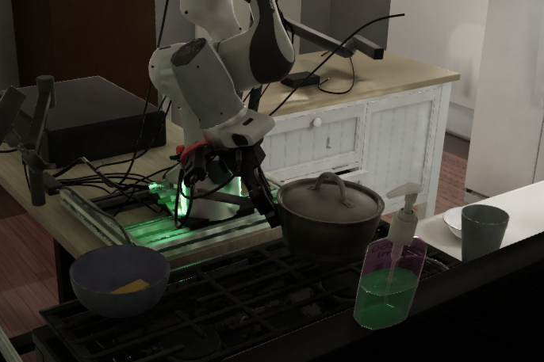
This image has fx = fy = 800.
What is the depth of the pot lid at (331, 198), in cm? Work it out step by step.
Real span ~ 19.4 cm
Edges: (276, 198), (382, 198)
Span in pixels = 382 - 276 = 106 px
Distance = focal length * real span / span in pixels = 800 * 19.4 / 106 = 146.4 cm
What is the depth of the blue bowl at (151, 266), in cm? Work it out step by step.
Real span ~ 16.0 cm
Edges: (70, 281), (167, 281)
Span in pixels = 167 - 70 = 97 px
Distance = focal length * real span / span in pixels = 800 * 16.0 / 97 = 132.0 cm
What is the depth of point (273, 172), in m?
2.624
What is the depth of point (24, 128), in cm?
226.4
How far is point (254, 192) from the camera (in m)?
1.369
